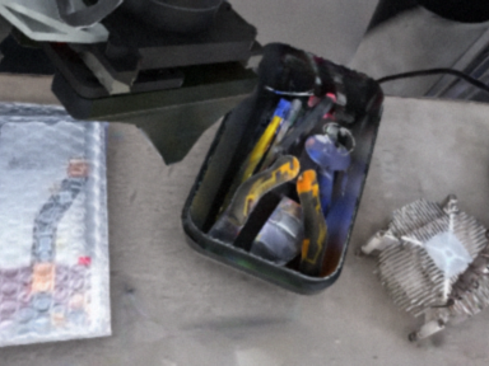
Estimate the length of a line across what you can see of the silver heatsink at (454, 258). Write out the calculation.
True span ≈ 8.7 cm
Edge pixels: (417, 200), (485, 307)
Span in the image = √((485 - 417)² + (307 - 200)²) = 127 px
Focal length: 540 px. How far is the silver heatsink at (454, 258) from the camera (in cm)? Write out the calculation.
Distance = focal length × true span / span in the image = 540 × 8.7 / 127 = 37.0 cm
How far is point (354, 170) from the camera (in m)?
0.412
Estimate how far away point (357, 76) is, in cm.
44.1
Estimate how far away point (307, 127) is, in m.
0.436
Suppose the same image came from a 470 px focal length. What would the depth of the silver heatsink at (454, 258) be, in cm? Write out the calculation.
Distance = focal length × true span / span in the image = 470 × 8.7 / 127 = 32.2 cm
